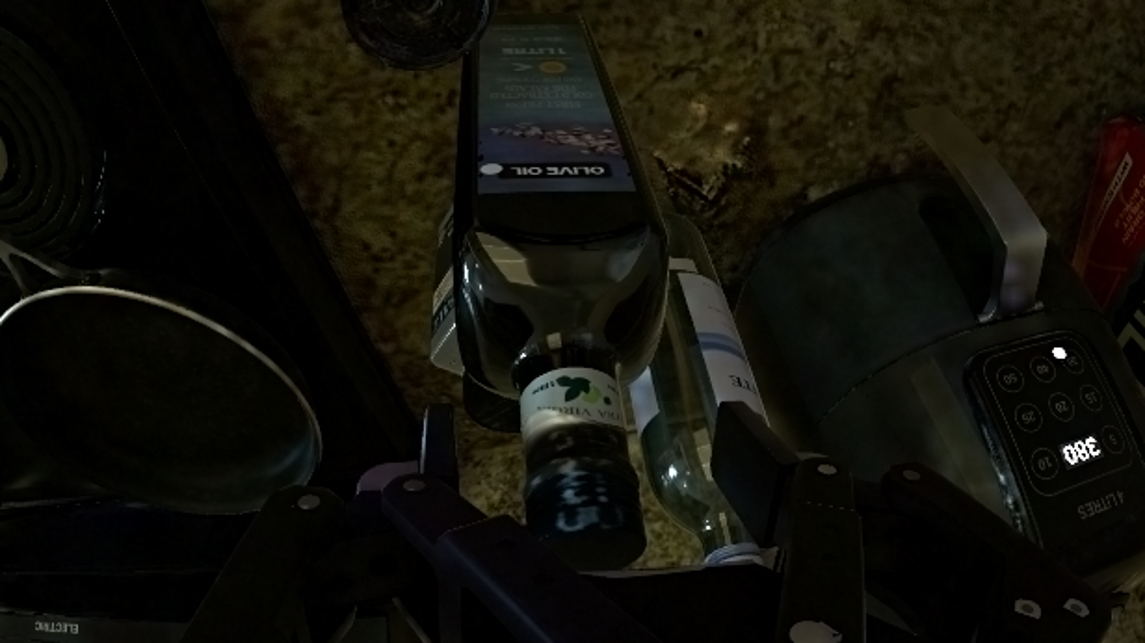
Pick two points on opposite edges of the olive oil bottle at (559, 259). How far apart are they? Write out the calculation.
Actual size ≈ 7.0 cm
Edge pixels: (452, 259), (668, 259)
Size in the image = 668 − 452 = 216 px
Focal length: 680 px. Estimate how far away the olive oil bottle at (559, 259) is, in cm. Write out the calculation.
Depth = focal length × actual size / size in the image = 680 × 7.0 / 216 = 22.0 cm
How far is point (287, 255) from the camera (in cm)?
42.8
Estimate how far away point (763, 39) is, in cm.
36.9
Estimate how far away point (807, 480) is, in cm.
11.9
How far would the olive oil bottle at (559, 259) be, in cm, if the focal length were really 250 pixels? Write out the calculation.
Depth = focal length × actual size / size in the image = 250 × 7.0 / 216 = 8.1 cm
